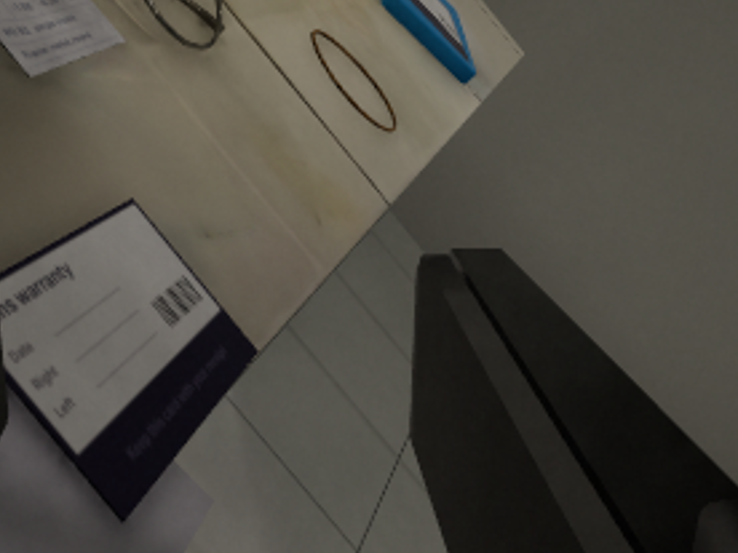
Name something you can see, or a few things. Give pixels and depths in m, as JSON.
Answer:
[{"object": "white prescription slip", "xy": [41, 30], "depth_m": 0.281}, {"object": "blue packet", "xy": [423, 6], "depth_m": 0.697}]

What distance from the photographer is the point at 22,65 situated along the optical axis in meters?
0.262

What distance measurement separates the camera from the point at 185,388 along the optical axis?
0.755 feet

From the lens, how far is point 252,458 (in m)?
1.775

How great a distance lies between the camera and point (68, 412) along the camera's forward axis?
0.192 meters

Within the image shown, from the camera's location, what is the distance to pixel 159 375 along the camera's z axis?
8.84 inches

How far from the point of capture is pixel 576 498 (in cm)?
4.3

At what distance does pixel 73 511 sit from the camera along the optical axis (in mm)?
180

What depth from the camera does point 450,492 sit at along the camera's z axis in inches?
2.54
